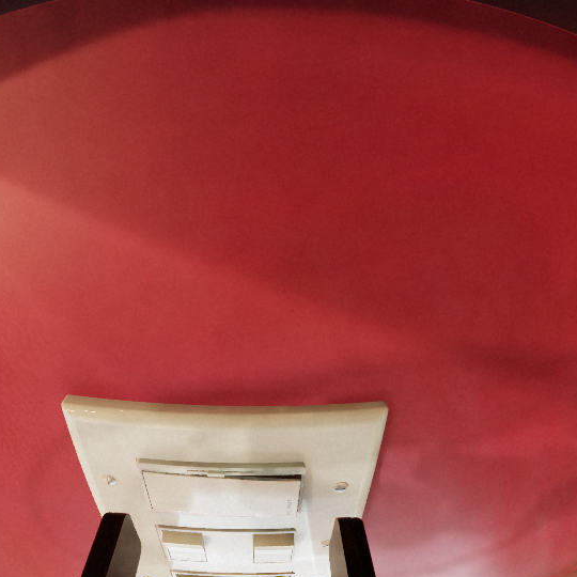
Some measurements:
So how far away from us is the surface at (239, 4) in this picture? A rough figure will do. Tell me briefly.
Approximately 9 cm.
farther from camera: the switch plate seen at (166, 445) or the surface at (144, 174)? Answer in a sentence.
The switch plate seen at (166, 445) is deeper.
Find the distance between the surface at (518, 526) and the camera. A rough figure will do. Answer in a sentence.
The depth is 19 cm.
